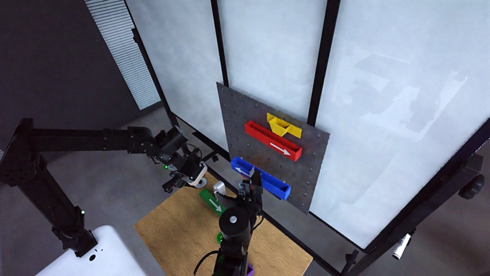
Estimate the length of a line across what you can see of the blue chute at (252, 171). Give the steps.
True size ~ 19.5 cm
Edges: (232, 159), (289, 193)
Size in the image = sqrt((289 - 232)**2 + (193 - 159)**2) = 66 px
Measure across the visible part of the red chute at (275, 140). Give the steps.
True size ~ 19.6 cm
Edges: (245, 123), (300, 155)
Size in the image = sqrt((300 - 245)**2 + (155 - 123)**2) = 64 px
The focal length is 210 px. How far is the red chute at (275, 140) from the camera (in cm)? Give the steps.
Depth = focal length * true size / size in the image = 210 * 19.6 / 64 = 64.3 cm
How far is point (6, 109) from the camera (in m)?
1.65
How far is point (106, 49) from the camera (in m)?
1.92
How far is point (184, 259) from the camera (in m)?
0.68
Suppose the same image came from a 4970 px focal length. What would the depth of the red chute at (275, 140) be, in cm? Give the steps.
Depth = focal length * true size / size in the image = 4970 * 19.6 / 64 = 1522.1 cm
